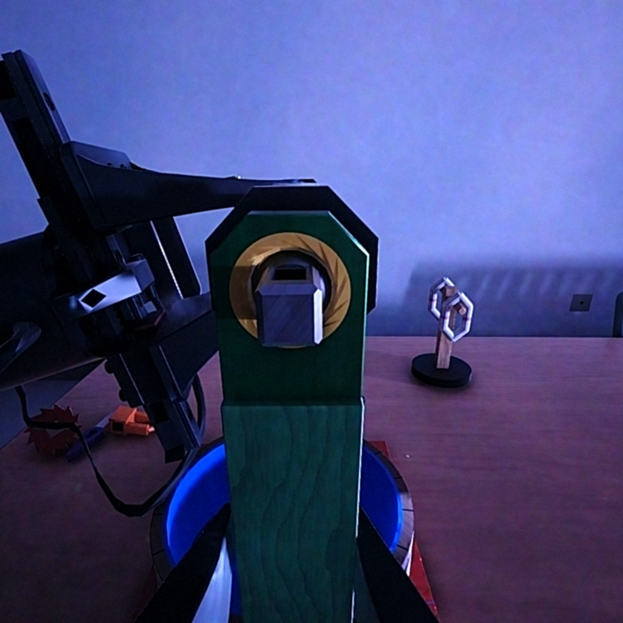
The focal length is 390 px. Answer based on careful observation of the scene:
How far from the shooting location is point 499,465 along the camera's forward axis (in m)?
0.28

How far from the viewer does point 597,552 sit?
0.713 ft

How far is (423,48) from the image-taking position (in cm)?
156.6

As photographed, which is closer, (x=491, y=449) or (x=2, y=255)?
(x=2, y=255)

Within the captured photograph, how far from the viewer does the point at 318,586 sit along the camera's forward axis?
9.3 centimetres

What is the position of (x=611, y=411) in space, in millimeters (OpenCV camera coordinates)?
(268, 89, 346)

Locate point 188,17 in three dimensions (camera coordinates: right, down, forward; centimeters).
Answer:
(-49.5, -117.8, 155.6)

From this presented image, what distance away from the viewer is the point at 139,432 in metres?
0.32

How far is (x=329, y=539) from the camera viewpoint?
8.8 centimetres

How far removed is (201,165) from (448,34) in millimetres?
1150

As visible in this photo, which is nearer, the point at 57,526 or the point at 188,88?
the point at 57,526

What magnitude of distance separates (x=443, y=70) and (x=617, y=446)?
5.632 feet

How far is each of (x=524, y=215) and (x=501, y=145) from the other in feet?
1.09

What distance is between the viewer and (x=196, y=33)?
157.2 cm

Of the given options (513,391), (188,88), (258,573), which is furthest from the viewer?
(188,88)

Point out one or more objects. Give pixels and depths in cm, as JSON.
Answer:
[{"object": "white hexagonal ring", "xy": [443, 322], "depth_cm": 35.8}, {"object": "green post", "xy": [309, 457], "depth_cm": 8.0}, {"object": "orange bracket", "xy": [121, 417], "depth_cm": 31.7}, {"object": "wheel", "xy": [39, 441], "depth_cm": 28.8}]

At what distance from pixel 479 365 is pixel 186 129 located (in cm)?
169.2

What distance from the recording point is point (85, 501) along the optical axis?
0.832 feet
